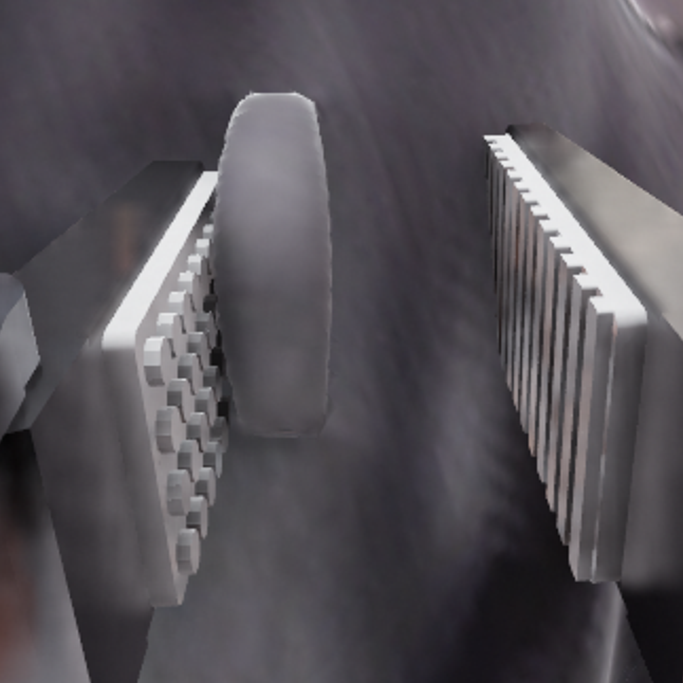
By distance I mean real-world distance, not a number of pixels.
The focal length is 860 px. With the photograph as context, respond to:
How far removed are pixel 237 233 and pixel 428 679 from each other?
4.8cm

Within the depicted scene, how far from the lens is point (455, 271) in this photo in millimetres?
95

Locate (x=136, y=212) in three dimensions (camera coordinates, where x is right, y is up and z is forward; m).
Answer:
(-0.017, 0.011, 0.074)

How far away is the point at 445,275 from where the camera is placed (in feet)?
0.309

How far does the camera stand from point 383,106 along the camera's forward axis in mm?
95

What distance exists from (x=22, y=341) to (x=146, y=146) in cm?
5.1

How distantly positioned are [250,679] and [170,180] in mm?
47

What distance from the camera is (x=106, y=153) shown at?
92 mm

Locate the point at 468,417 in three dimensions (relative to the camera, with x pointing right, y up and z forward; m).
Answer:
(0.014, -0.008, 0.092)

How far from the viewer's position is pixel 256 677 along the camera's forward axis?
0.079 m

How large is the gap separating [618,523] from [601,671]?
42 mm

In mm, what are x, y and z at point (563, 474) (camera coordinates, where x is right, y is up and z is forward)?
(17, -10, 65)

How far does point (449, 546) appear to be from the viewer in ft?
0.288

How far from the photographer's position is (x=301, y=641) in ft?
0.266

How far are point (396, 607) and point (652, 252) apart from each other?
0.045 metres

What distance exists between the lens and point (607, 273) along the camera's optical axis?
5.9 centimetres

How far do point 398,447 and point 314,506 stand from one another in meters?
0.011

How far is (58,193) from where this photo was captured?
0.297ft
